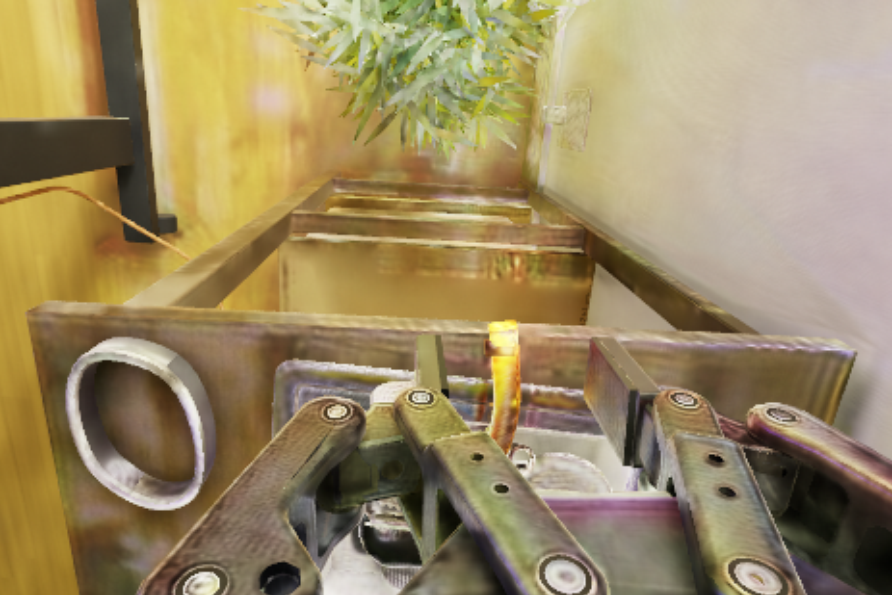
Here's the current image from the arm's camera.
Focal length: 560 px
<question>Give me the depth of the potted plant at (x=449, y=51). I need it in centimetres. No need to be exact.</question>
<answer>About 51 cm.</answer>
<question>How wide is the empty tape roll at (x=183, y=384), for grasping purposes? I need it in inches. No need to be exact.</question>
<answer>About 2 in.</answer>
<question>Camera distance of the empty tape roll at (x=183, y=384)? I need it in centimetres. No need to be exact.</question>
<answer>About 23 cm.</answer>
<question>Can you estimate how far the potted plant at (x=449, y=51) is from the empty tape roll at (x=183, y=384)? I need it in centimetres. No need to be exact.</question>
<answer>About 41 cm.</answer>
